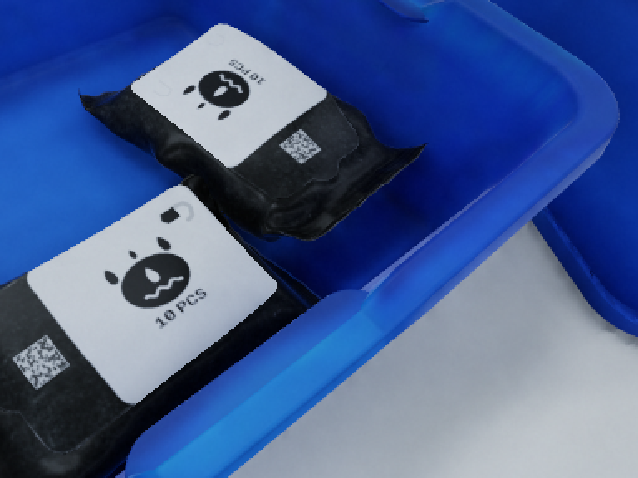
Input: depth of the spot at (525, 131)
Answer in cm.
Output: 23.0
Input: Check whether the distance from the camera to the spot at (183, 472) is below 9.5 centimeters.
Output: Nope
Input: If you stretched a string from the black package located at (238, 136) straight to the spot at (30, 25), how long would it be in cm?
Output: 12.4
Input: More than 10 centimeters between the camera and the black package located at (238, 136)?
Output: Yep
Input: Need depth of the spot at (30, 25) from the camera. Answer in cm.
Output: 26.5
Input: What's the depth to the spot at (555, 268) in cm?
Output: 27.7
